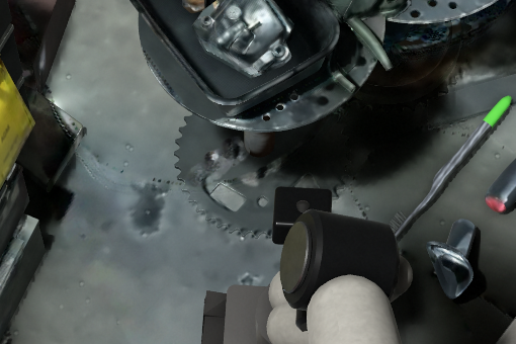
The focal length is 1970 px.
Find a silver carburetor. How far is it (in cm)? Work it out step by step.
Pixel: (262, 49)
Endpoints: (217, 0), (276, 68)
Apparent span = √((276 − 217)² + (68 − 0)²) = 90 px
Actual span ≈ 7.4 cm
Distance = focal length × actual span / apparent span = 1970 × 7.4 / 90 = 162.0 cm
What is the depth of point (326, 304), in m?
1.202
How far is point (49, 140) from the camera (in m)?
1.772
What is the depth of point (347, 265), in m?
1.223
